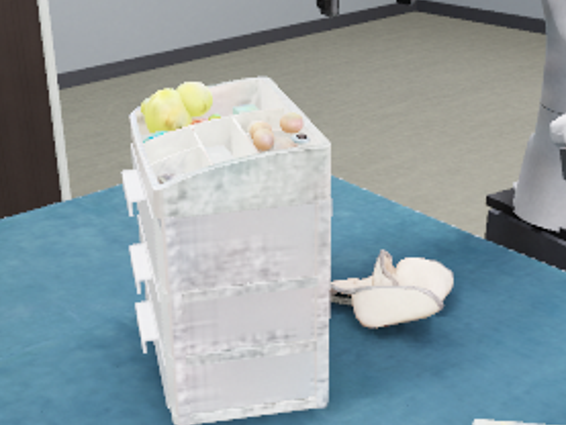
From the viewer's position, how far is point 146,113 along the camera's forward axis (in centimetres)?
80.5

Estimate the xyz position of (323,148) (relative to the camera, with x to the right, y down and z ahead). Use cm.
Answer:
(3.0, -4.8, 67.9)

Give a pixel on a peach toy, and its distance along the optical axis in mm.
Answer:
(264, 129), 694 mm

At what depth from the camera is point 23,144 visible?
186.9cm

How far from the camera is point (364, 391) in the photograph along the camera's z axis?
80.3cm

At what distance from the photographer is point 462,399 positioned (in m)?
0.79

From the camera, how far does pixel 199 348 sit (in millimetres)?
724

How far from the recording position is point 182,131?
2.520ft

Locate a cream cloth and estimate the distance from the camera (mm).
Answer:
(372,305), 893 mm

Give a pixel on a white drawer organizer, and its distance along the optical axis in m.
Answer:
(266, 297), 0.721 m

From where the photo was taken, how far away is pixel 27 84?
6.034ft

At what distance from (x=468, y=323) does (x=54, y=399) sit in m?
0.43

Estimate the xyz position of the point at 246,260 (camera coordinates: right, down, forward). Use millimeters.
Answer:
(-30, 39, 702)

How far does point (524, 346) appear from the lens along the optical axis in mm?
877

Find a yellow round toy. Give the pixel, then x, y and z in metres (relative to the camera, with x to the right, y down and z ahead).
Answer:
(186,99), at (-0.088, -0.103, 0.801)
